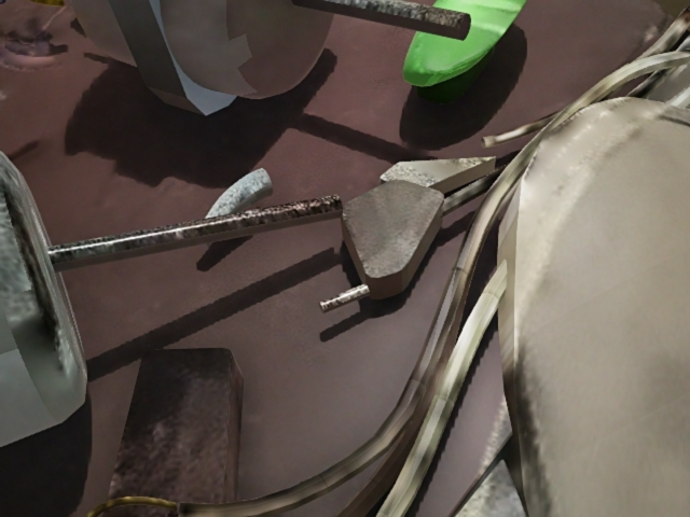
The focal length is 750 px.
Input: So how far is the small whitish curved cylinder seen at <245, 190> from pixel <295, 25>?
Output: 67 mm
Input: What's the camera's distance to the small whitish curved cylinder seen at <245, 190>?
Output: 249 mm
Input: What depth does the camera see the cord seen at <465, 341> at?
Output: 211 mm
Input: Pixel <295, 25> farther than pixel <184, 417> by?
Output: 67 mm
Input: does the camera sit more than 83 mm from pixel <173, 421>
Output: Yes
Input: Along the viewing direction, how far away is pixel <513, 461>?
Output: 205 mm
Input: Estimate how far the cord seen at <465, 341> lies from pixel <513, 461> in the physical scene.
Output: 35 mm
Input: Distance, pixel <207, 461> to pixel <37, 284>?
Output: 62 mm
